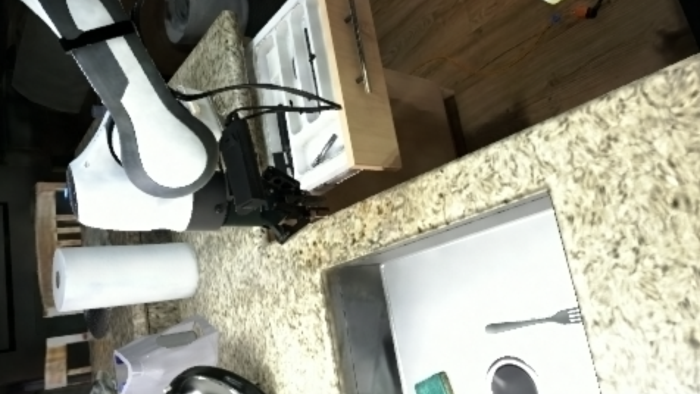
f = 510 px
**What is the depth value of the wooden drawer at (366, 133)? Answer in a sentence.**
The photo places the wooden drawer at (366, 133) at a depth of 945 mm.

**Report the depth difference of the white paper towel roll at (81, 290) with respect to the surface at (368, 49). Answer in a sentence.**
The distance from the camera to the white paper towel roll at (81, 290) exceeds that to the surface at (368, 49) by 174 mm.

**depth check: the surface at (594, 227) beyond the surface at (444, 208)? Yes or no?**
No

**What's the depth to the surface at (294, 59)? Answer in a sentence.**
The surface at (294, 59) is at a depth of 1132 mm.

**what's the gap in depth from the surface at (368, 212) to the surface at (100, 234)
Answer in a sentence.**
Compared with the surface at (368, 212), the surface at (100, 234) is farther from the lens by 788 mm.

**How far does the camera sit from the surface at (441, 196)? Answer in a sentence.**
In this image, the depth of the surface at (441, 196) is roughly 685 mm.

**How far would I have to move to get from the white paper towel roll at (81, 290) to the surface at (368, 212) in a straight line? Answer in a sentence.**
A string stretched from the white paper towel roll at (81, 290) to the surface at (368, 212) would measure 741 mm.

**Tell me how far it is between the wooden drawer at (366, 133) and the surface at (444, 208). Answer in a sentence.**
In the real scene, the wooden drawer at (366, 133) and the surface at (444, 208) are separated by 311 mm, point to point.

